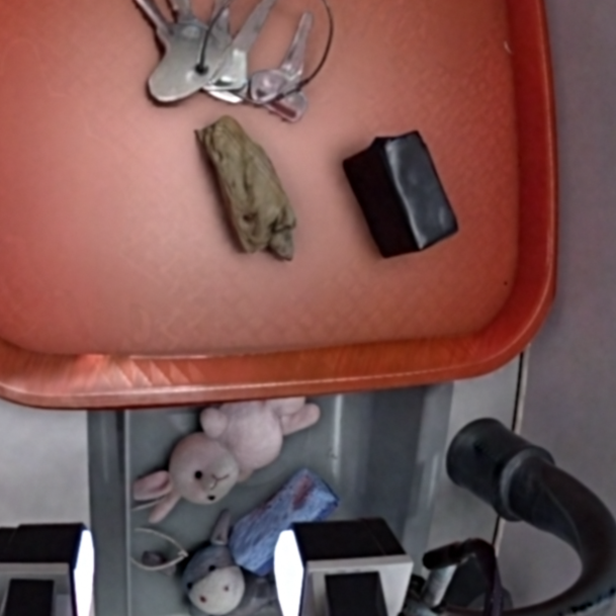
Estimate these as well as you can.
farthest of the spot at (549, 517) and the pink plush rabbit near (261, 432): The pink plush rabbit near (261, 432)
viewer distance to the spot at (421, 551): 12in
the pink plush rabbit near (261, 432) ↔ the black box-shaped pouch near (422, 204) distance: 6in
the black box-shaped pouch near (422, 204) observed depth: 9in
